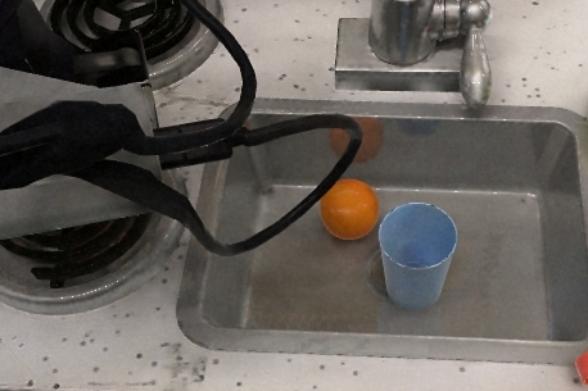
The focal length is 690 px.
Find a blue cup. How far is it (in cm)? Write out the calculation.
Pixel: (425, 231)
Edges: (381, 256), (451, 256)
Size in the image = 451 - 381 = 70 px
Physical size ≈ 4.3 cm
Depth = focal length * physical size / size in the image = 690 * 4.3 / 70 = 42.4 cm
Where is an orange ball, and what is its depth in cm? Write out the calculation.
Pixel: (351, 214)
Edges: (349, 179), (349, 239)
Size in the image = 239 - 179 = 60 px
Physical size ≈ 4.2 cm
Depth = focal length * physical size / size in the image = 690 * 4.2 / 60 = 48.3 cm
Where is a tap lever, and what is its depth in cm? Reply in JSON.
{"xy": [465, 16], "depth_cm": 44.1}
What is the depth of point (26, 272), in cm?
40.3
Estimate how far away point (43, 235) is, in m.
0.401
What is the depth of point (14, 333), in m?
0.392
